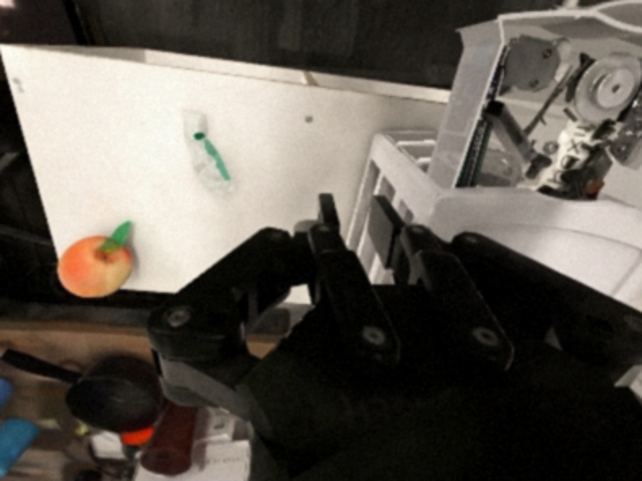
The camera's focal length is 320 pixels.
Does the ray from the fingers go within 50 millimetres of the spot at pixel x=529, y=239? no
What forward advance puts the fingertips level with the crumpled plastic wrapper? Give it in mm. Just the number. 183
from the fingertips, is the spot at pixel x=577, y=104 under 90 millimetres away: no
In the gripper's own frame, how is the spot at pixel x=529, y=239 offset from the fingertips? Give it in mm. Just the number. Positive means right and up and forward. 129, -37, 30
